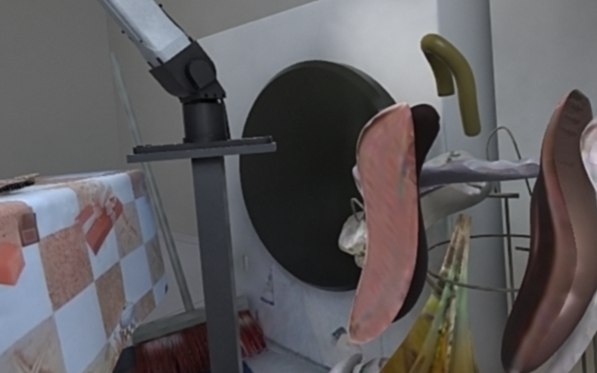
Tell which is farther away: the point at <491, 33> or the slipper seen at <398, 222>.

the point at <491, 33>

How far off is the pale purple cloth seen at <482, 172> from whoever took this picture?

roughly 427 millimetres

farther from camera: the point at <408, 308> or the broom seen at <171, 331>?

the broom seen at <171, 331>

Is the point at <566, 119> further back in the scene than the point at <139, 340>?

no

